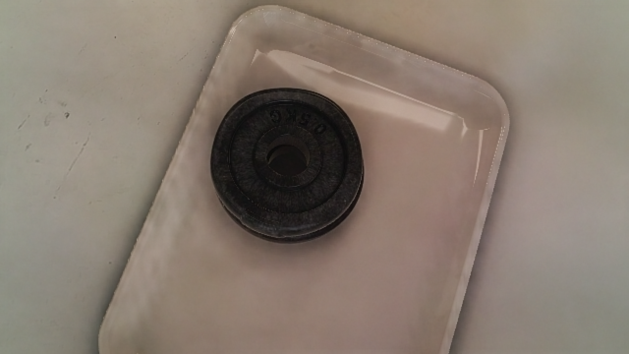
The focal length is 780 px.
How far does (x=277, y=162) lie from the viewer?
1.611 ft

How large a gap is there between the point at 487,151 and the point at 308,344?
17.0cm

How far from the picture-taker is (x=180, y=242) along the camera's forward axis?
46.9 centimetres

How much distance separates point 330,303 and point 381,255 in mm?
44

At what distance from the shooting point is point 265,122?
1.543 ft

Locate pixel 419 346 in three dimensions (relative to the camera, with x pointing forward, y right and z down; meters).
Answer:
(0.464, 0.063, 0.101)

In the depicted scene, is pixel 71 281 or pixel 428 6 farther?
pixel 428 6

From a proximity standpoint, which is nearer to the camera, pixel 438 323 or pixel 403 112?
pixel 438 323

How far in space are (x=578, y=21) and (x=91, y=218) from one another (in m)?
0.363

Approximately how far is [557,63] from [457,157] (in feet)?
0.355

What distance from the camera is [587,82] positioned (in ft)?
1.777

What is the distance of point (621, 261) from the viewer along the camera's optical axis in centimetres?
50.3

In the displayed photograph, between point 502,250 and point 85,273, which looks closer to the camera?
point 85,273

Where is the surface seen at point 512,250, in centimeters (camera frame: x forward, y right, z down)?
(49.6, 12.7, 4.7)

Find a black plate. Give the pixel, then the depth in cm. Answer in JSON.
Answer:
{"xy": [261, 128], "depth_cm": 46.9}

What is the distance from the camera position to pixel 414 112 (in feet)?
1.686

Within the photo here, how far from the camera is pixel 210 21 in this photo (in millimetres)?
522

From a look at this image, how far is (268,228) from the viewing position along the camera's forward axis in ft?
1.462
